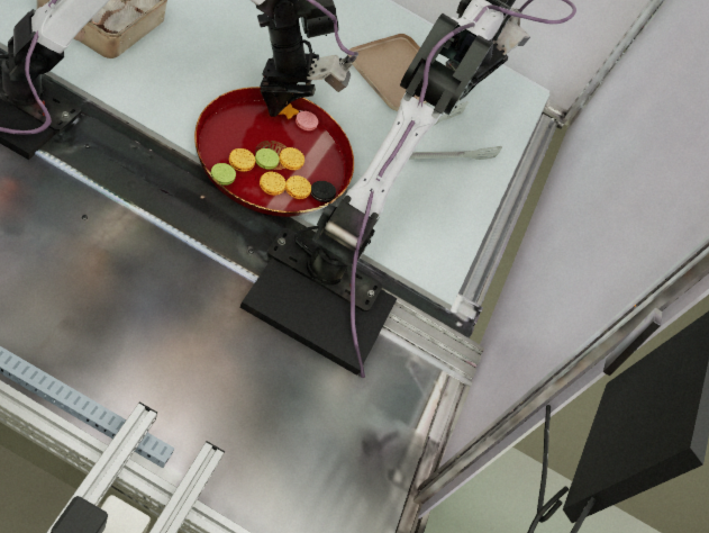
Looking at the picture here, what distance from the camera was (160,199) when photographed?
1.387 meters

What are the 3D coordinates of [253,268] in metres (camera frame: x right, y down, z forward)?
(-0.171, 0.003, 1.371)

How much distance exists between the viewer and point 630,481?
2.172 ft

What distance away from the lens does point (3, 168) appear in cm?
132.7

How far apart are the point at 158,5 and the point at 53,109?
326 millimetres

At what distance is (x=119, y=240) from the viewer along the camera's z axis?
1.322m

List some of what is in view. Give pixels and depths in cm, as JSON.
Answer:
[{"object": "dark red round tray", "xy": [228, 128], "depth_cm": 152.0}, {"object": "metal cookie box", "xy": [109, 46], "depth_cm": 150.4}]

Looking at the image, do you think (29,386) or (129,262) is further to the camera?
(129,262)

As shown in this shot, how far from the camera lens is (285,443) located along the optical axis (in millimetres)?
1223

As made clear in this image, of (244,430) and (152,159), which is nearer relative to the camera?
(244,430)

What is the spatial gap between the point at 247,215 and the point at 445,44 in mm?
448

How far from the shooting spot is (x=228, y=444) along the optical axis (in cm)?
119.4

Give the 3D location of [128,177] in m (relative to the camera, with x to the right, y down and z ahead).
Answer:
(-0.389, -0.154, 1.392)

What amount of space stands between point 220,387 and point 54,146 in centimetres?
51.6

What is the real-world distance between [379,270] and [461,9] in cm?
48.3

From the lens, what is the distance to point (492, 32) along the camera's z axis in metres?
1.377

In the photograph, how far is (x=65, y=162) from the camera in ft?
4.488

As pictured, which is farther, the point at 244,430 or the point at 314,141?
the point at 314,141
